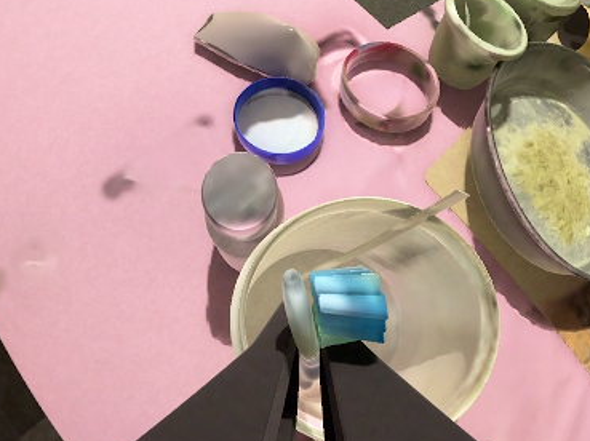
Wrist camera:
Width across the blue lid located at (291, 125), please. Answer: 0.073 m.
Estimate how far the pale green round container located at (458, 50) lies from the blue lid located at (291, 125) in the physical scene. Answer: 0.157 m.
